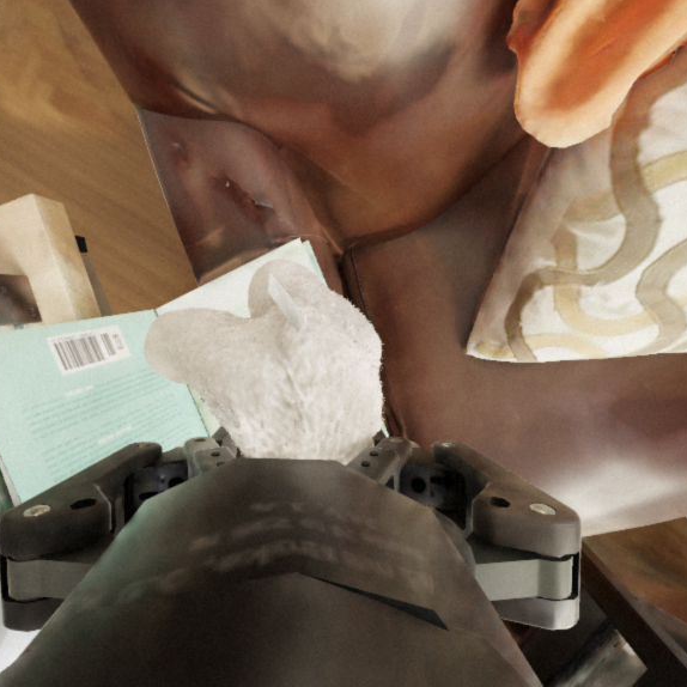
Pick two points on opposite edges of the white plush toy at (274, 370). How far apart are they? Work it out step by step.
Physical size ≈ 7.8 cm
Opposite edges: (219, 424), (348, 301)
Apparent size = √((348 - 219)² + (424 - 301)²) = 178 px
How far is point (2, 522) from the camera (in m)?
0.088
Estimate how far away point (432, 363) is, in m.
0.510
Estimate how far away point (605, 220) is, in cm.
31.3
